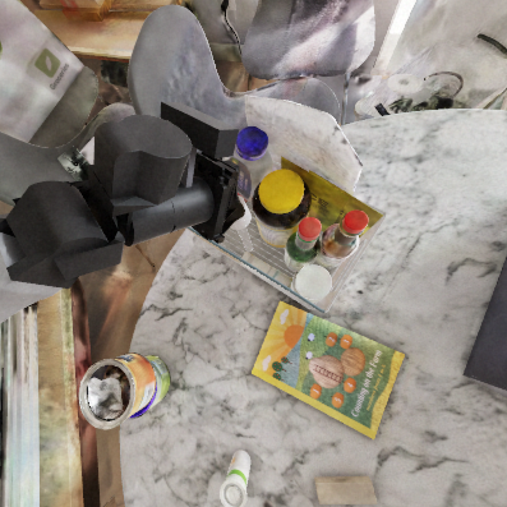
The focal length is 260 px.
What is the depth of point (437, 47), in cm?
107.1
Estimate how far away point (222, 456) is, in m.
0.413
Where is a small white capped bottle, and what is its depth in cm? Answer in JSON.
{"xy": [242, 461], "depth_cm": 37.5}
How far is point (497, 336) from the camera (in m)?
0.336
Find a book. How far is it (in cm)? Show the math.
Location: (313, 355)
Edges: (311, 406), (345, 328)
Apparent span = sqrt((345 - 311)^2 + (406 - 328)^2) = 85 px
Physical span: about 13.0 cm
Distance from the camera = focal length * physical span / apparent span = 260 * 13.0 / 85 = 39.8 cm
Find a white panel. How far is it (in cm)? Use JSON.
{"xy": [325, 146], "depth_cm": 27.0}
